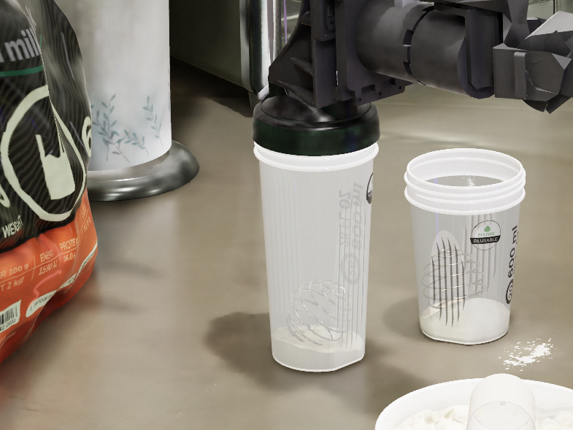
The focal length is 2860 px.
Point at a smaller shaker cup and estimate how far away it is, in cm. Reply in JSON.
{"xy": [447, 250], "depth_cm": 217.9}
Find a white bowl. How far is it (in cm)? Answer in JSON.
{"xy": [399, 412], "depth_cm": 194.7}
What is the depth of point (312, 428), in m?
2.072
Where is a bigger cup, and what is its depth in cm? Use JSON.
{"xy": [326, 209], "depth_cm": 211.5}
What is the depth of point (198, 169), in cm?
259.5
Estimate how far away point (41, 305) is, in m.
2.231
